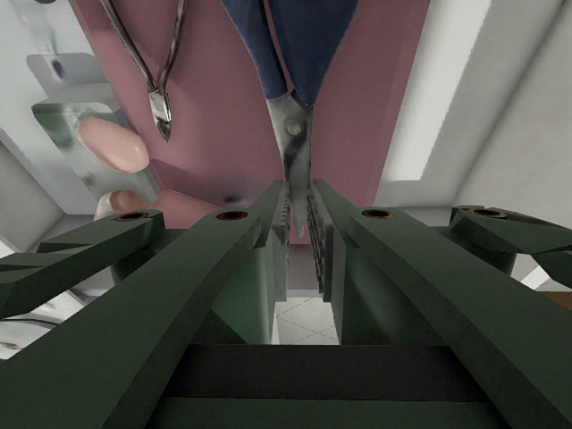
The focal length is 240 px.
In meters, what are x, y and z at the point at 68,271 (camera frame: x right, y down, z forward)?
(-0.028, 0.007, 0.031)

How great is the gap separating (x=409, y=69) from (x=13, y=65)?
251 millimetres

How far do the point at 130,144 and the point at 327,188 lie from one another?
11.8cm

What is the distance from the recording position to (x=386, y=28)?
10.6 centimetres

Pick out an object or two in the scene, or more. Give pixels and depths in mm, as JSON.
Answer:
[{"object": "silver metal nippers", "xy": [162, 97], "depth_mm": 125}, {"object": "blue handled scissors", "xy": [306, 27], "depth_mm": 75}]

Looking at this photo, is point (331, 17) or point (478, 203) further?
point (478, 203)

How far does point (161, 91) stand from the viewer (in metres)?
0.123

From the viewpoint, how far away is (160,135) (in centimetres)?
14.4

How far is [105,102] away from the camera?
0.460 feet

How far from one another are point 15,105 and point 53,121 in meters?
0.083

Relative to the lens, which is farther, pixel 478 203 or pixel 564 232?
pixel 478 203

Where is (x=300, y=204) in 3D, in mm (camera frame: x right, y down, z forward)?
(8, -5, 129)

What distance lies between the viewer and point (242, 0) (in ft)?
0.240

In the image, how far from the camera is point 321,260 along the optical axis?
0.218 feet

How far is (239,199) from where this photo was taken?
177mm

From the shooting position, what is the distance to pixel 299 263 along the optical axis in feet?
0.686

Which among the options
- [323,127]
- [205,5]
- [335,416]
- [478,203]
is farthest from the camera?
[478,203]

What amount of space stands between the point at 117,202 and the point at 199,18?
12.6 cm
